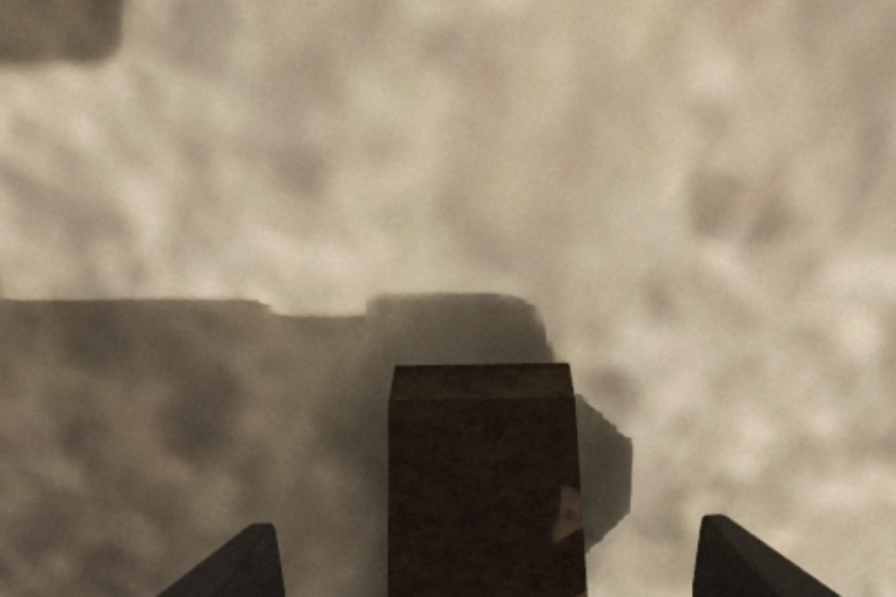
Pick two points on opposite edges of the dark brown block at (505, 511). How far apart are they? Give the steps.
Actual size ≈ 2.8 cm
Edges: (387, 514), (582, 510)
Apparent size = √((582 − 387)² + (514 − 510)²) = 195 px
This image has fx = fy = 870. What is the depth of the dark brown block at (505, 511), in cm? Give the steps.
Distance from the camera = focal length × actual size ÷ apparent size = 870 × 2.8 ÷ 195 = 12.5 cm
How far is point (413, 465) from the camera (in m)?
0.119
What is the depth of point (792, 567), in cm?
9.3
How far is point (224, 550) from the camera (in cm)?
10.0
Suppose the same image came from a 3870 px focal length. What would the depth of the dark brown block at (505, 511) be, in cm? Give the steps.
Distance from the camera = focal length × actual size ÷ apparent size = 3870 × 2.8 ÷ 195 = 55.6 cm
